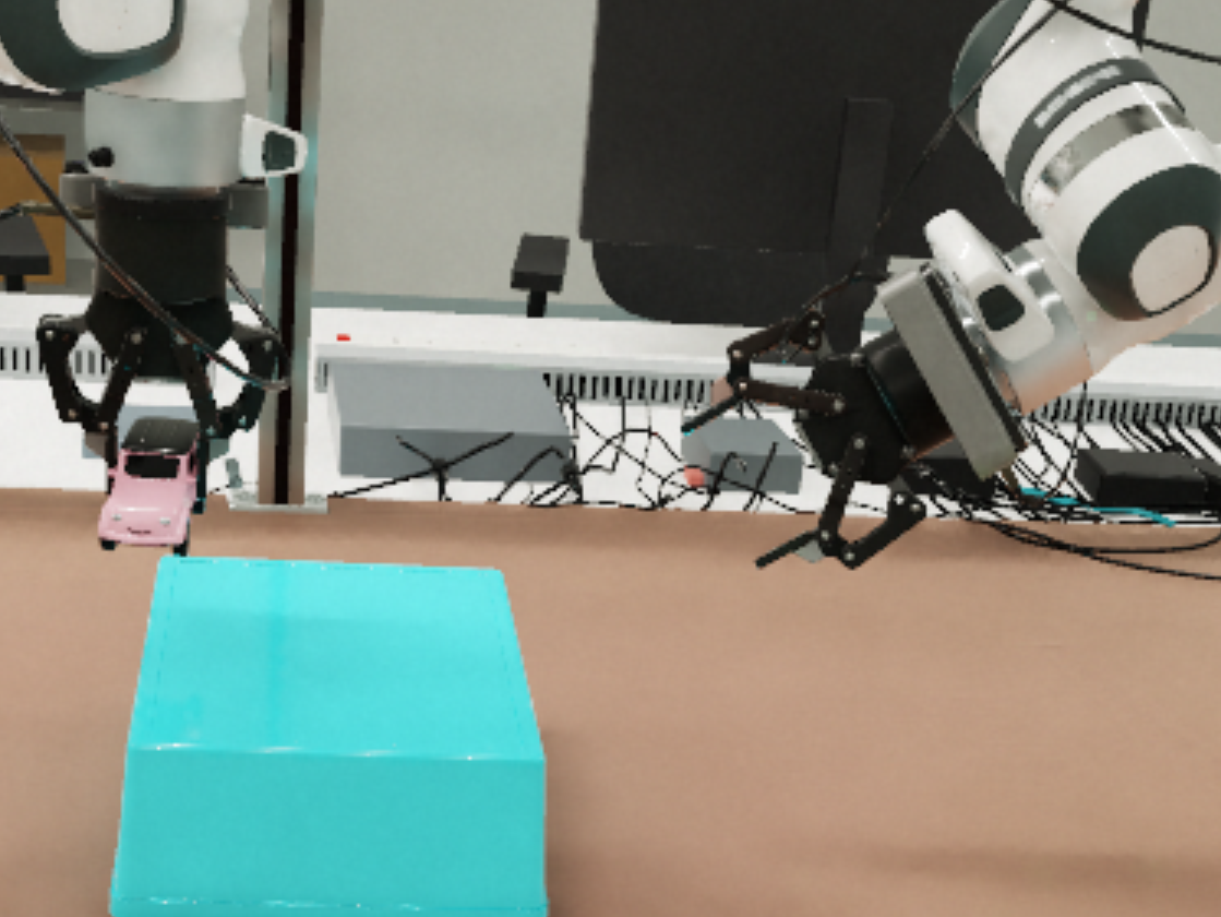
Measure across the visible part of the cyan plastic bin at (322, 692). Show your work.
True size ≈ 22.7 cm
Edges: (127, 738), (542, 749)
Size in the image = √((542 - 127)² + (749 - 738)²) = 415 px
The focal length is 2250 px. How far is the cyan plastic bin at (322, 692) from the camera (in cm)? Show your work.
Depth = focal length × true size / size in the image = 2250 × 22.7 / 415 = 123.1 cm
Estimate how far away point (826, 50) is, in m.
2.400
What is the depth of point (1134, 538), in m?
2.024
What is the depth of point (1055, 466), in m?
2.245
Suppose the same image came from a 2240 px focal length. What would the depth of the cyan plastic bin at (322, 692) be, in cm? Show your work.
Depth = focal length × true size / size in the image = 2240 × 22.7 / 415 = 122.5 cm
